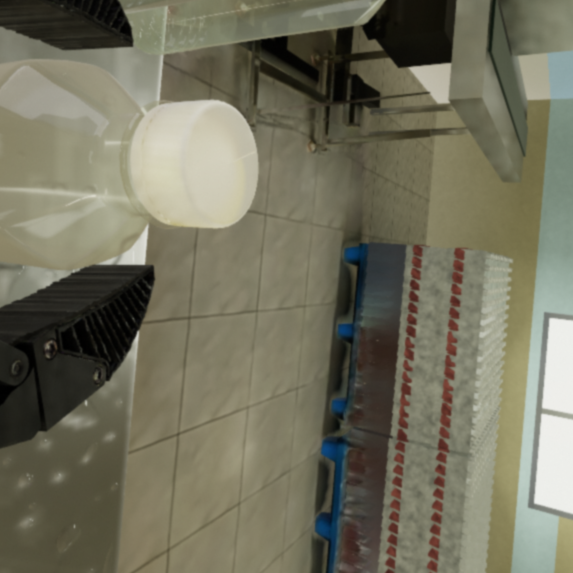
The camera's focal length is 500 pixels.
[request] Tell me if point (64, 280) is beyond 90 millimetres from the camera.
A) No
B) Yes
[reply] B
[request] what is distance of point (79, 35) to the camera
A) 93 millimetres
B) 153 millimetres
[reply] B
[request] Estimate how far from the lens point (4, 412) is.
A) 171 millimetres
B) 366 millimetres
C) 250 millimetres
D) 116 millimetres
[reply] D
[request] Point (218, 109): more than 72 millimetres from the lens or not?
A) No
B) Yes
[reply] B
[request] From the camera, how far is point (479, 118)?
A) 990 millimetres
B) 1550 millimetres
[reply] B
